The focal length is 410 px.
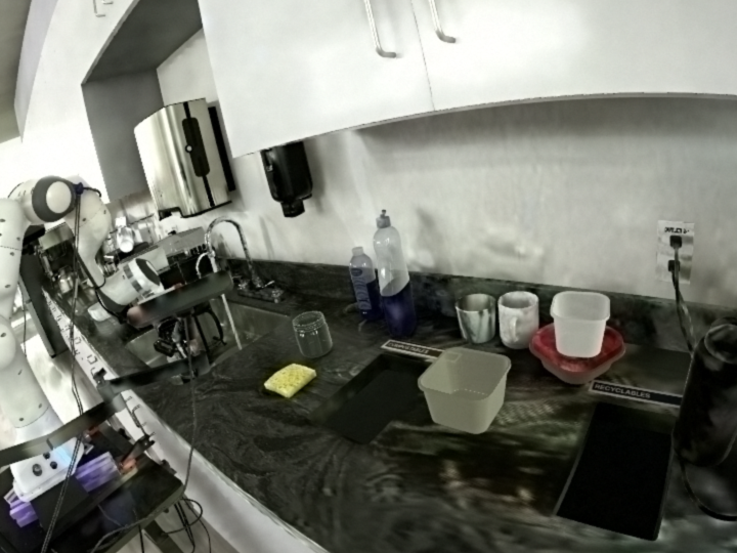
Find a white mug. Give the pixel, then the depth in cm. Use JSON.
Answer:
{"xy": [518, 323], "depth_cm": 73.3}

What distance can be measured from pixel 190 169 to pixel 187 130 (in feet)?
0.414

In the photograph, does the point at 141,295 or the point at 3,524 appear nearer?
the point at 3,524

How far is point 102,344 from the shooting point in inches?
48.35

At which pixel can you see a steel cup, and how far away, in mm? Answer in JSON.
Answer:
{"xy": [479, 330], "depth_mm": 794}

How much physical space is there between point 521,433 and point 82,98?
1.726 meters

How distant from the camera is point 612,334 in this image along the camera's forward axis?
2.086 feet

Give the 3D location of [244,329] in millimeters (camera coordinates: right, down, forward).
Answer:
(-442, 185, 1394)

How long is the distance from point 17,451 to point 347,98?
670 mm

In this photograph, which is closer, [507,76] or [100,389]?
[507,76]

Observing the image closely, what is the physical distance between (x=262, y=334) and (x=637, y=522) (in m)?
1.239

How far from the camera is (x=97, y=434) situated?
0.879 metres

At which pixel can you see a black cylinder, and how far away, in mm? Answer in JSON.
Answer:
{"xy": [710, 414], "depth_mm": 354}

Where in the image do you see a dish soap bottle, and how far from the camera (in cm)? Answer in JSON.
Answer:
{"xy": [396, 306], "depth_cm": 85.9}

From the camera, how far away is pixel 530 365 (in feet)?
2.304

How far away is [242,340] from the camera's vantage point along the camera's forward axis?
1.380 m

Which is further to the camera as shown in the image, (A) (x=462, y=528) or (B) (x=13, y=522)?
(B) (x=13, y=522)

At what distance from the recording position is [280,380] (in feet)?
2.587

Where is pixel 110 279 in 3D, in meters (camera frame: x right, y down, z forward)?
(-0.729, -0.001, 0.994)

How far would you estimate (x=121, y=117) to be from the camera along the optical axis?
1.309m

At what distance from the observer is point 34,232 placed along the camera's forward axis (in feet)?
3.353
